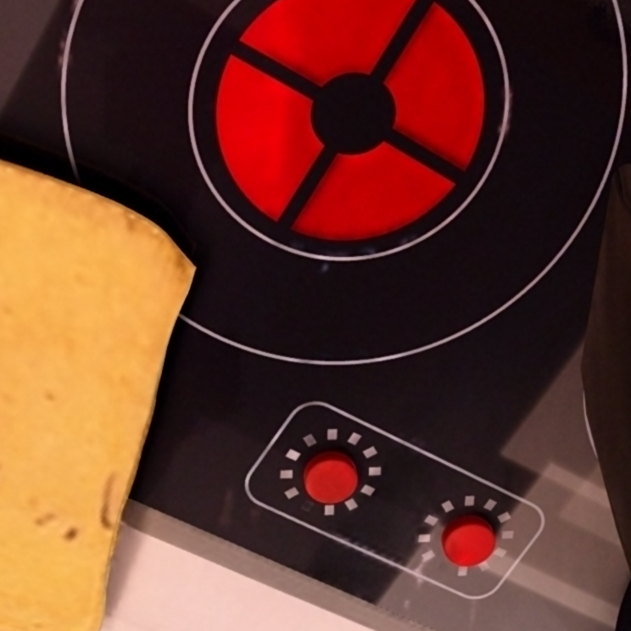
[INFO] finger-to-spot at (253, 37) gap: 10.6 centimetres
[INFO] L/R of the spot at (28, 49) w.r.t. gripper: Left
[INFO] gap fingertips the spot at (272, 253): 11.3 centimetres
